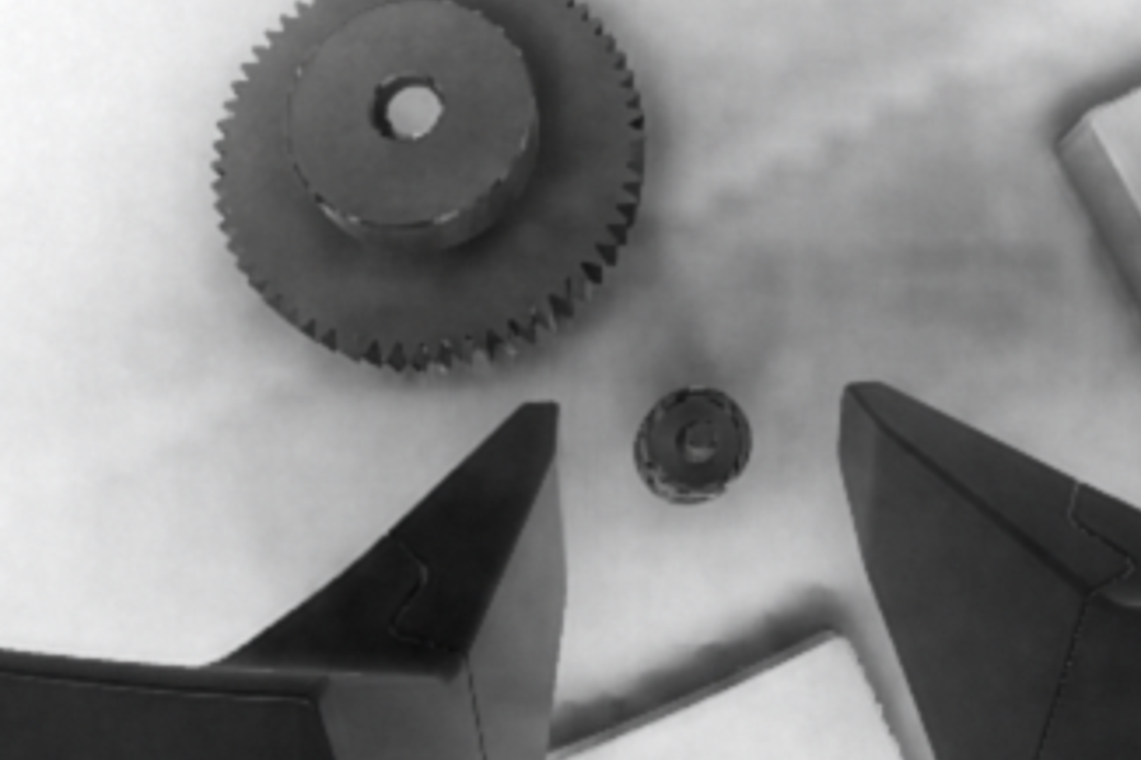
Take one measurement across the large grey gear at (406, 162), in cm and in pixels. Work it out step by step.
True span ≈ 6.2 cm
Opposite edges: (210, 162), (644, 162)
Apparent span = 644 - 210 = 434 px
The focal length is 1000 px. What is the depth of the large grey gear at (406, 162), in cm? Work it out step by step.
Distance from the camera = focal length × true span / apparent span = 1000 × 6.2 / 434 = 14.3 cm
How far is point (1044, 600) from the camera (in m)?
0.064
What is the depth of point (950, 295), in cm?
14.0
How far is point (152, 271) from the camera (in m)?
0.143
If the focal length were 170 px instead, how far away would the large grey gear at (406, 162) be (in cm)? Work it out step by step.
Distance from the camera = focal length × true span / apparent span = 170 × 6.2 / 434 = 2.4 cm
